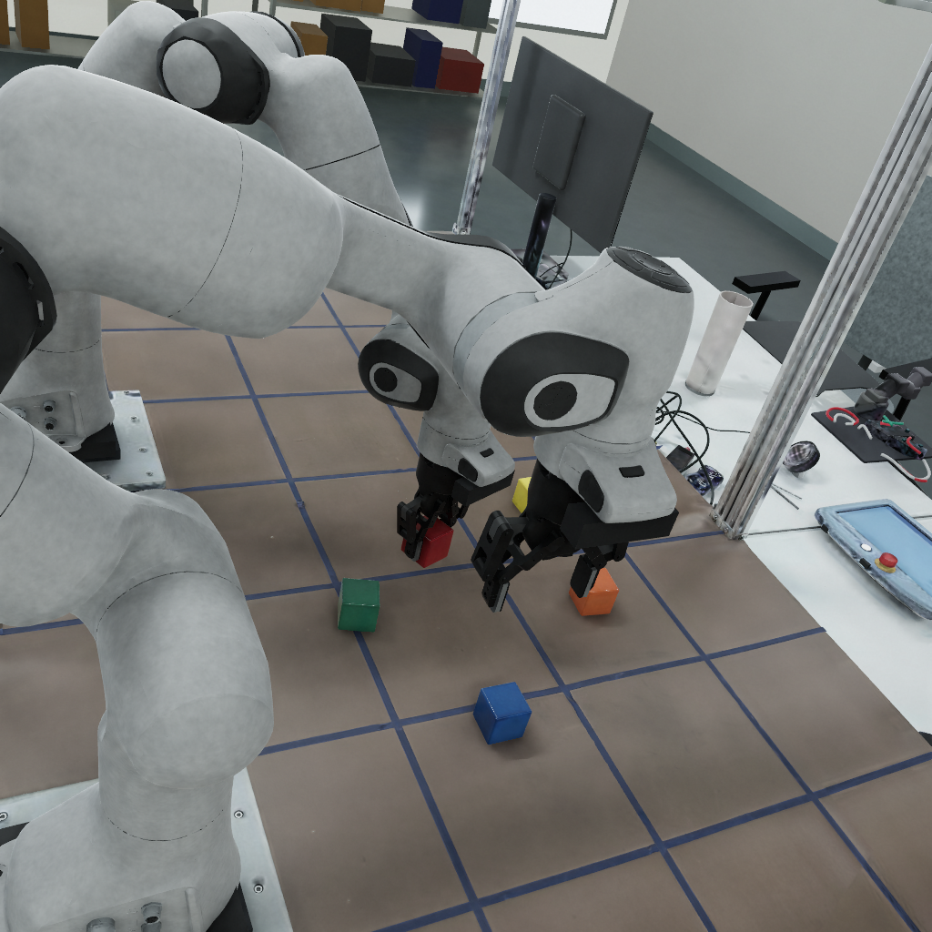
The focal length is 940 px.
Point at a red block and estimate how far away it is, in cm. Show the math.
Location: (430, 550)
Edge pixels: (429, 565), (443, 522)
Span in the image = √((443 − 429)² + (565 − 522)²) = 45 px
True span ≈ 6.3 cm
Depth = focal length × true span ÷ span in the image = 940 × 6.3 ÷ 45 = 131.6 cm
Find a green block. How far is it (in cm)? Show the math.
Location: (359, 605)
Edge pixels: (356, 630), (361, 579)
Span in the image = √((361 − 356)² + (630 − 579)²) = 51 px
True span ≈ 6.8 cm
Depth = focal length × true span ÷ span in the image = 940 × 6.8 ÷ 51 = 125.3 cm
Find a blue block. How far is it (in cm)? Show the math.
Location: (503, 723)
Edge pixels: (495, 685), (508, 739)
Span in the image = √((508 − 495)² + (739 − 685)²) = 56 px
True span ≈ 6.7 cm
Depth = focal length × true span ÷ span in the image = 940 × 6.7 ÷ 56 = 112.5 cm
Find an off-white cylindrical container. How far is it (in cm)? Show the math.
Location: (733, 310)
Edge pixels: (697, 394), (738, 293)
Span in the image = √((738 − 697)² + (394 − 293)²) = 109 px
True span ≈ 24.5 cm
Depth = focal length × true span ÷ span in the image = 940 × 24.5 ÷ 109 = 211.3 cm
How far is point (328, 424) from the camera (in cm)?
162.7
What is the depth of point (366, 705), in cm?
115.5
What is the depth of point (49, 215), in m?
0.440
